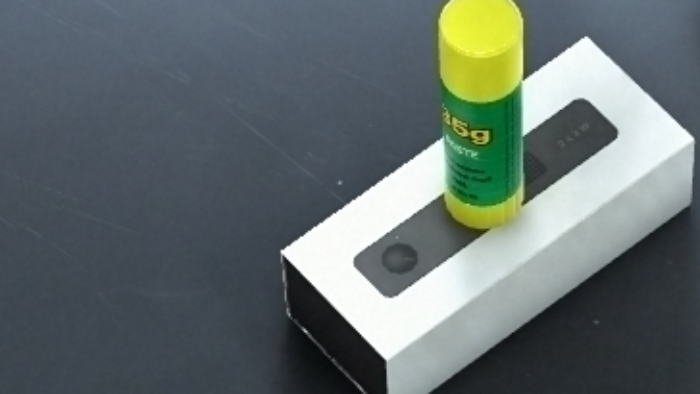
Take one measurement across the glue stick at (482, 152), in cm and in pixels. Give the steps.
True span ≈ 2.9 cm
Opposite edges: (444, 154), (522, 151)
Span in the image = √((522 - 444)² + (154 - 151)²) = 78 px
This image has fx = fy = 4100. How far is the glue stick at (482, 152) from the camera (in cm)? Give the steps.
Depth = focal length · true span / span in the image = 4100 · 2.9 / 78 = 152.4 cm
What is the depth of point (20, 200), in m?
1.64
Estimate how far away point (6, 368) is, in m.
1.60
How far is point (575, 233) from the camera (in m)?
1.56
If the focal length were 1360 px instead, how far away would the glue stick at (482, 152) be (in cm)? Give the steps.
Depth = focal length · true span / span in the image = 1360 · 2.9 / 78 = 50.6 cm
